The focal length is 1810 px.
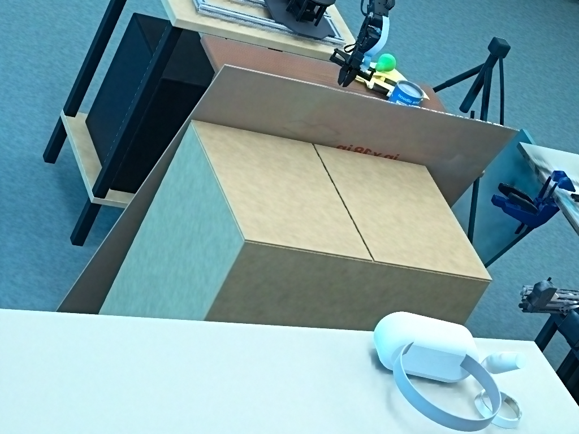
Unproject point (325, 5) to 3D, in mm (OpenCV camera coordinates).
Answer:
(83, -480, 4120)

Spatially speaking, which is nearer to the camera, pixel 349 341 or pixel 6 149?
pixel 349 341

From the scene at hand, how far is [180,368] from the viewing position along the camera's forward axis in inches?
113.04

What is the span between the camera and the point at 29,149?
4575mm

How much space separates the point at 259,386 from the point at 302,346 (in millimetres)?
169

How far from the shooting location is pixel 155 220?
144.13 inches

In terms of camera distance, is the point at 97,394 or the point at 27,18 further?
the point at 27,18

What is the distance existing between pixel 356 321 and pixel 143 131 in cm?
91.7

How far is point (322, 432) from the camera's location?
9.496 feet

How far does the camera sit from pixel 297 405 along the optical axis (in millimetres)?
2925

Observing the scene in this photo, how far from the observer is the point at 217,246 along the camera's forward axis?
340.2 cm

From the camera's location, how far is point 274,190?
349.8cm

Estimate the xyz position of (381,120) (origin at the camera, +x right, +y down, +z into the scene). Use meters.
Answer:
(0.188, -0.198, 3.702)

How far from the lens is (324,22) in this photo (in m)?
4.22

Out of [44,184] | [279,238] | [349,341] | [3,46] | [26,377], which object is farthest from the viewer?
[3,46]

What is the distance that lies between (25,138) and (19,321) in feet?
6.13

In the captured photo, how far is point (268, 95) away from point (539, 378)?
2.549 feet
